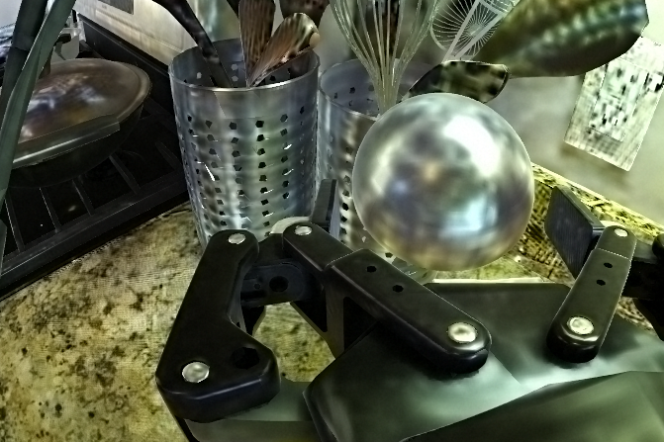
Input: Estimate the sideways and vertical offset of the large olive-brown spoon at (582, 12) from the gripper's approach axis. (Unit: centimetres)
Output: right by 8.1 cm, up by 7.9 cm
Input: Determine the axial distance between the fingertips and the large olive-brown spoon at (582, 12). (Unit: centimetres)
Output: 4.9 cm
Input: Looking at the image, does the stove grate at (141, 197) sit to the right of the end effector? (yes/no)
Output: no
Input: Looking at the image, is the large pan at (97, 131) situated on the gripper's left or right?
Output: left
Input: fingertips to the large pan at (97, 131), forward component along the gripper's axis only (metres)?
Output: 0.121 m
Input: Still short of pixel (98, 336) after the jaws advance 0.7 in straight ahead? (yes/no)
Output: yes
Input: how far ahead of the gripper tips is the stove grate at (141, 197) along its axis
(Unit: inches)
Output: 7.5 in
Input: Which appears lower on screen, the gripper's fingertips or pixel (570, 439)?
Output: pixel (570, 439)
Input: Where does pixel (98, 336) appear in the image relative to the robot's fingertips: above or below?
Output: below
